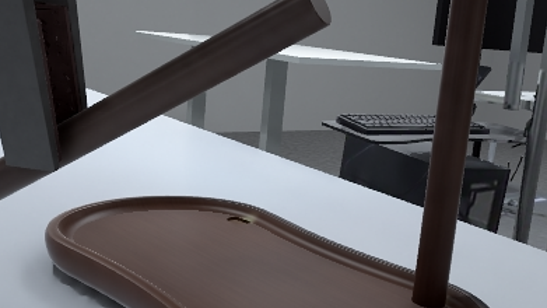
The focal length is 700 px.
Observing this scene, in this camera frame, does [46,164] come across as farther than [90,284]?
No

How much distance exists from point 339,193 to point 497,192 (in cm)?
148.8

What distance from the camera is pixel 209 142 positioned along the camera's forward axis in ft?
2.43

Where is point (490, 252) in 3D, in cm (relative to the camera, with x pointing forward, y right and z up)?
(44.7, 13.7, -6.2)

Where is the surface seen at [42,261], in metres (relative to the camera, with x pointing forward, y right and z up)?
(0.363, -0.119, -0.055)

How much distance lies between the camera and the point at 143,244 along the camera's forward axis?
1.186 ft

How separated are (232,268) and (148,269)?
0.04 meters

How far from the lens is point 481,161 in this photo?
6.632 ft

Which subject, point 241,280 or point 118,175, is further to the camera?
point 118,175

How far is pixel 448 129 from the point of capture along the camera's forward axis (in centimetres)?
29.8

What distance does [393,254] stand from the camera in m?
0.43

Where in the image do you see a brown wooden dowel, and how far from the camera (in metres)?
(186, 67), 0.231 metres

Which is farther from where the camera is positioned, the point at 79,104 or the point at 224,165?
the point at 224,165

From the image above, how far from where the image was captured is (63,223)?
37.0 cm

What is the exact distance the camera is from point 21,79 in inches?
9.42

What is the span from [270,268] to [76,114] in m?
0.13

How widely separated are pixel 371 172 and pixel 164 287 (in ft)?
6.23

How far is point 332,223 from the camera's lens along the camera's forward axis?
0.48m
